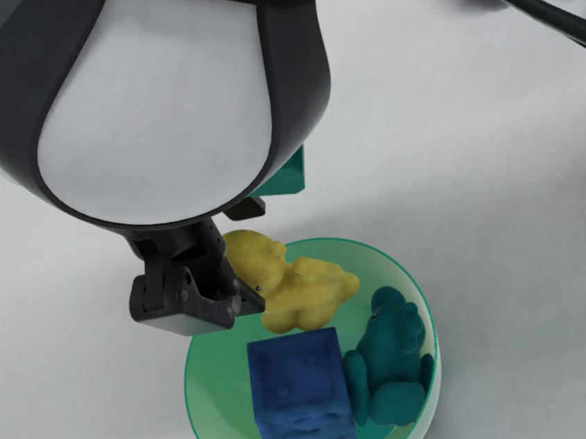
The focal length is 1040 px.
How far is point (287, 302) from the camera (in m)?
0.60
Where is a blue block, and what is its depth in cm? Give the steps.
Pixel: (321, 407)
Edges: (252, 404), (346, 386)
Apparent span = sqrt((346 - 252)**2 + (404 - 386)**2) = 96 px
Physical span ~ 5.4 cm
Distance = focal length * physical span / apparent span = 1040 * 5.4 / 96 = 58.5 cm
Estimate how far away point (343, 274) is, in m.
0.61
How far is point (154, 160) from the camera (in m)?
0.26
